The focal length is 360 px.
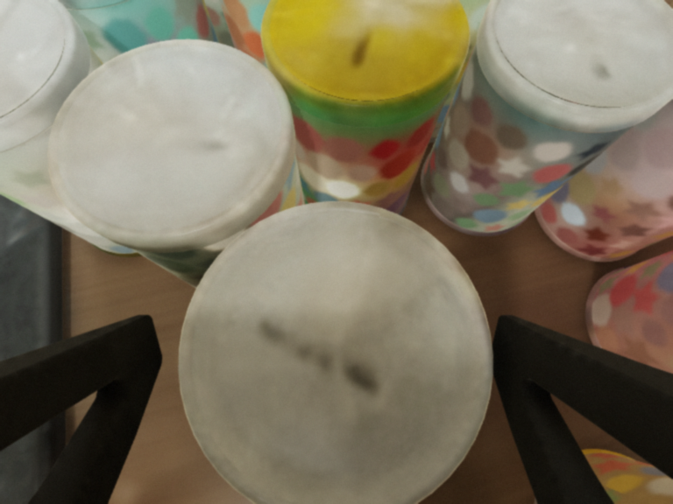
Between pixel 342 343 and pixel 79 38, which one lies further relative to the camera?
pixel 79 38

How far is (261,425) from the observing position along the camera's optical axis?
0.066m

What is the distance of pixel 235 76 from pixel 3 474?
0.175 meters

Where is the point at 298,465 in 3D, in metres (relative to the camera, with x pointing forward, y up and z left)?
(0.064, -0.039, 0.007)

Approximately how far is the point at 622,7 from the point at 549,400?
0.412ft

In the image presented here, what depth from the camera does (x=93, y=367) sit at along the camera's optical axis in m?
0.064

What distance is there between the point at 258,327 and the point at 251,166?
41 mm

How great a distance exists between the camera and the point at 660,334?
134mm

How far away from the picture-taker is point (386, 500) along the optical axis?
62mm

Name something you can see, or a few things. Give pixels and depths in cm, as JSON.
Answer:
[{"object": "white lidded jar", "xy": [500, 150], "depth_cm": 12.7}]

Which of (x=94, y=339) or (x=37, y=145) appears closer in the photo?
(x=94, y=339)

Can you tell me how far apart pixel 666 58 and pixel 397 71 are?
8.3 centimetres

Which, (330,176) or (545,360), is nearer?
(545,360)

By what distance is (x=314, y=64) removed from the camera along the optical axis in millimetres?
102

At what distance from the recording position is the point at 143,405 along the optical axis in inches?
3.14

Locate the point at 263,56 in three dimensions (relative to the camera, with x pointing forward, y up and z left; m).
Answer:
(0.156, 0.086, 0.032)

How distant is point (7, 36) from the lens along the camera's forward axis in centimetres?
10.6

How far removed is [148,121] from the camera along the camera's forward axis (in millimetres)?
92
